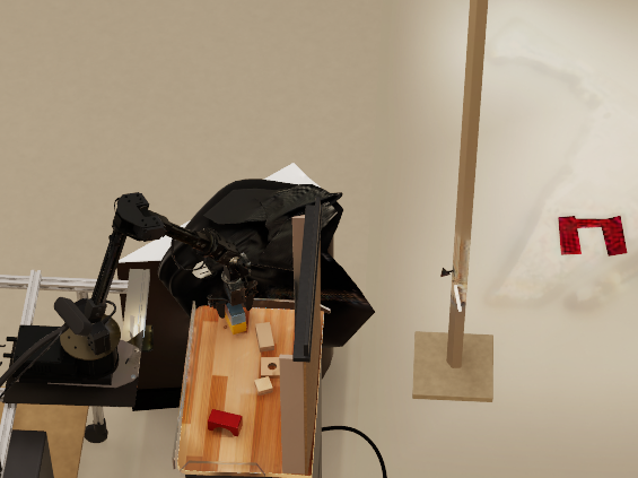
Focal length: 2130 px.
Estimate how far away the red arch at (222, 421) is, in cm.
413.1
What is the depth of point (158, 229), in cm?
385.4
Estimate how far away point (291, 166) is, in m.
4.577
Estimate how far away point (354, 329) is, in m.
4.600
